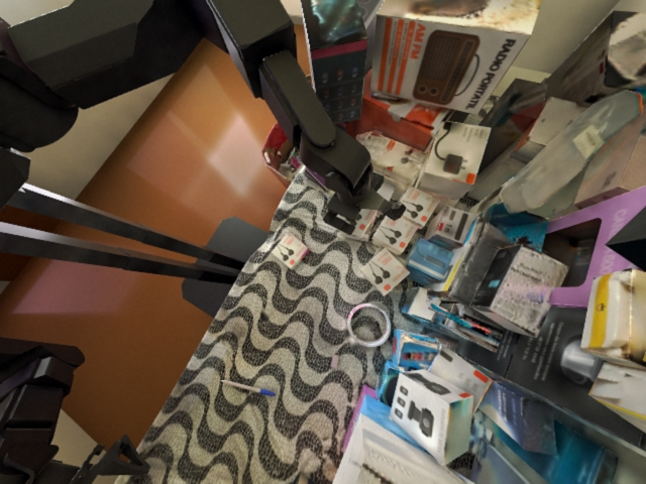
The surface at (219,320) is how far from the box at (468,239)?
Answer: The 3D distance between the box at (468,239) and the surface at (219,320) comes to 64.1 centimeters.
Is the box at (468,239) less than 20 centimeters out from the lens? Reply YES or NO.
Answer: NO
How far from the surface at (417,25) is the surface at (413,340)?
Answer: The surface at (413,340) and the surface at (417,25) sit about 56.8 centimeters from each other.
